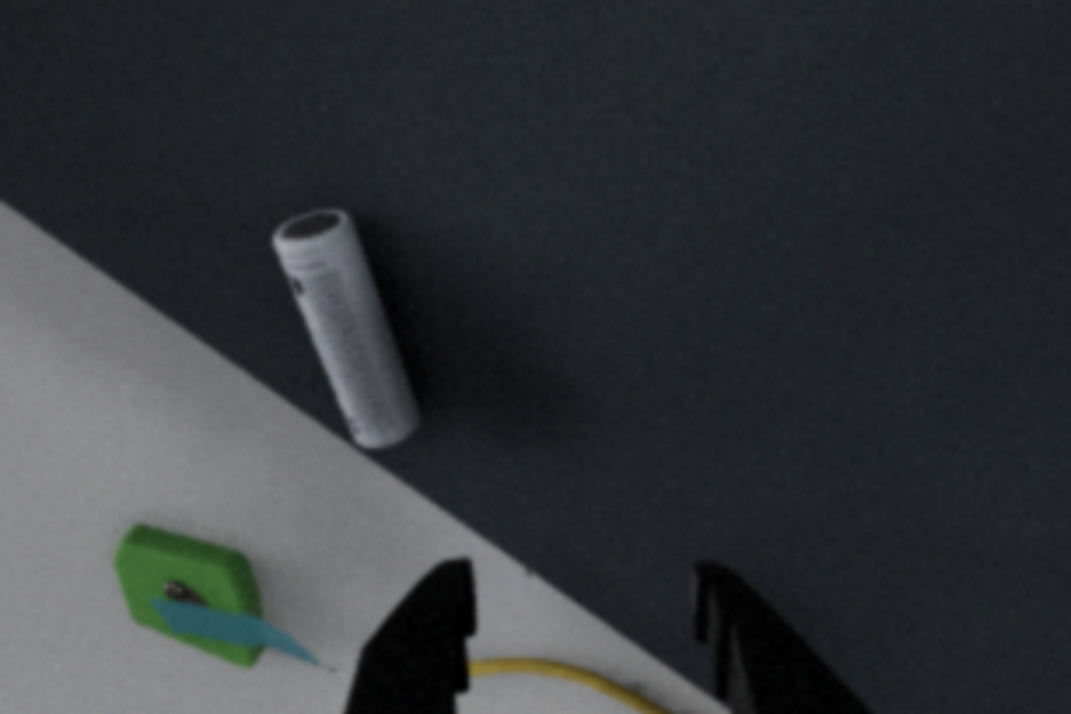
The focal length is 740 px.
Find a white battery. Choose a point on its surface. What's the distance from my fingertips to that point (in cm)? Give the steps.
Where the fingertips would meet: at (594, 569), depth ≈ 12.4 cm
White battery: at (386, 418), depth ≈ 15.2 cm
Ahead = object depth - fingertip depth = 15.2 - 12.4 = 2.8 cm
Right of the fingertips ≈ -4.3 cm
Down from the fingertips ≈ -2.1 cm
Total distance = √(ahead² + right² + down²) = √(2.8² + (-4.3)² + (-2.1)²) = 5.5 cm
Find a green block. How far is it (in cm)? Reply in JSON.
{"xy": [215, 610], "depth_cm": 21.6}
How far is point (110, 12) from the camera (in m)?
0.129
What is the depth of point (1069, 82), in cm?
11.0
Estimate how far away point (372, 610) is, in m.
0.218
